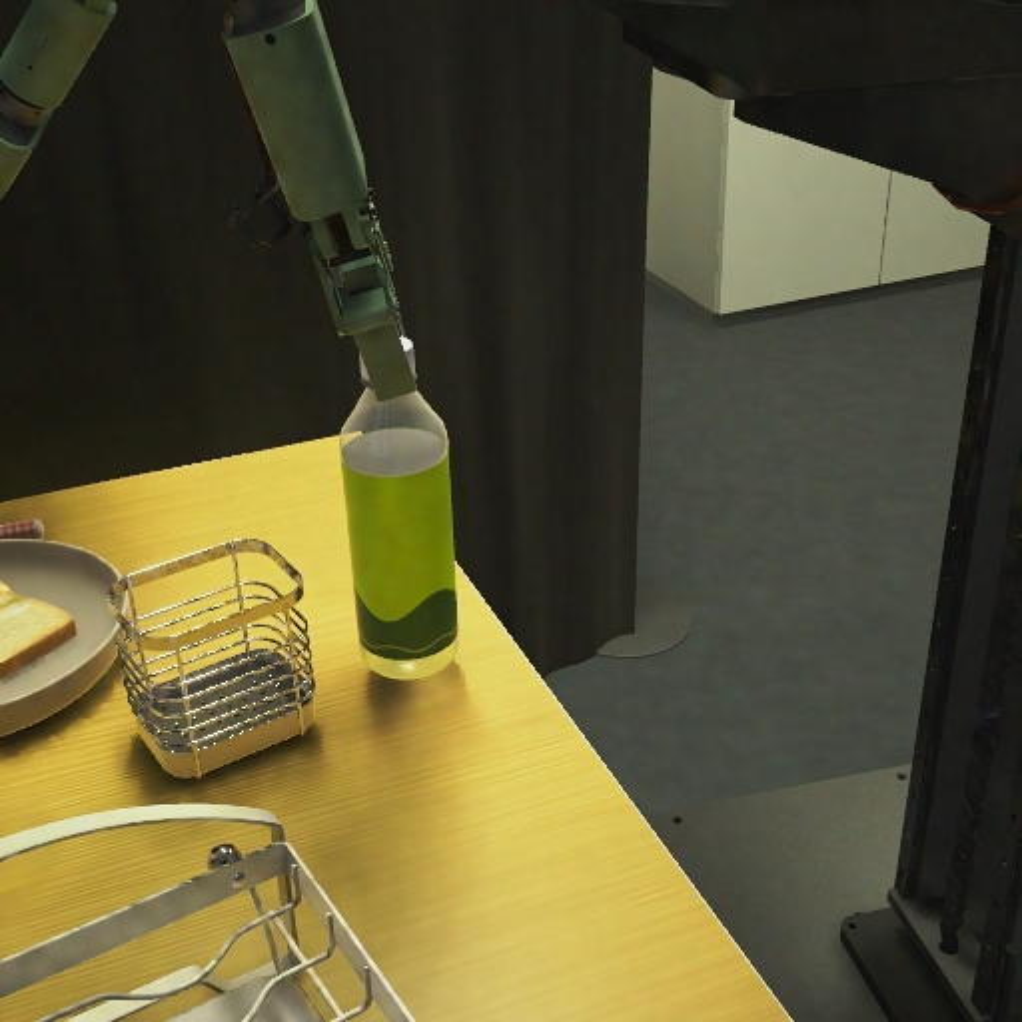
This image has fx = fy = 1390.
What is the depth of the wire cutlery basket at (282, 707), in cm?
82.2
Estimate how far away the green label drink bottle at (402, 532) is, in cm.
82.1
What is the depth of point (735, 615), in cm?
225.6
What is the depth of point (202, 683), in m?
0.86
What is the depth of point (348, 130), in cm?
68.6
